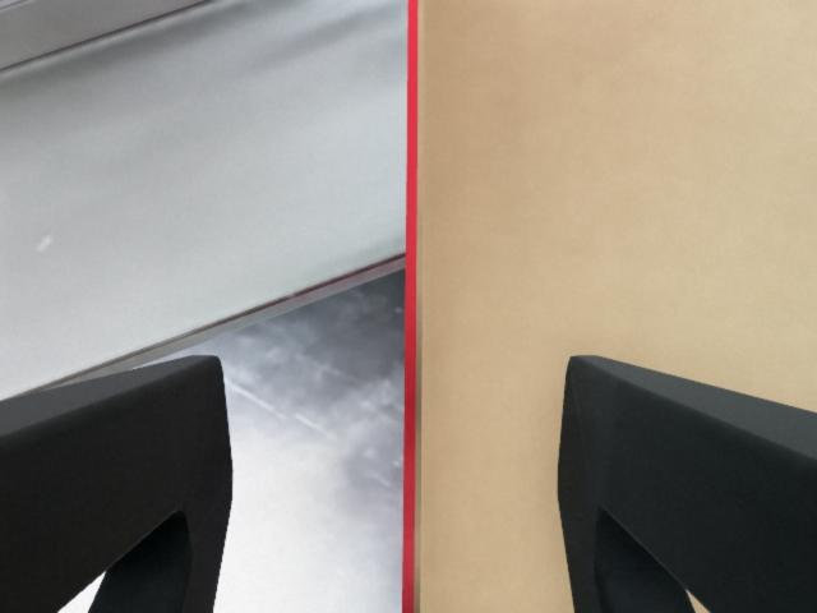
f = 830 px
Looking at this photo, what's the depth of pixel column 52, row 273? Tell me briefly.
Looks like 406 mm.

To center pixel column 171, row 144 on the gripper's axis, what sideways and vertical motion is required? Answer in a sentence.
You'd move 119 mm to the left and 54 mm down.

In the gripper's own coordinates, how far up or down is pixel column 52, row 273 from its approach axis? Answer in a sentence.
Go 109 mm down.

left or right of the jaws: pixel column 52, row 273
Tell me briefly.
Easy: left.

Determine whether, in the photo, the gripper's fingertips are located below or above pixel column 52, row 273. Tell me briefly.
In the photo, the gripper's fingertips are below pixel column 52, row 273.

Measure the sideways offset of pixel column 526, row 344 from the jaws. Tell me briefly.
Something like 17 mm to the right.

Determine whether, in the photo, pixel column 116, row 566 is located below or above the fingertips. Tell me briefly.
In the photo, pixel column 116, row 566 is below the fingertips.

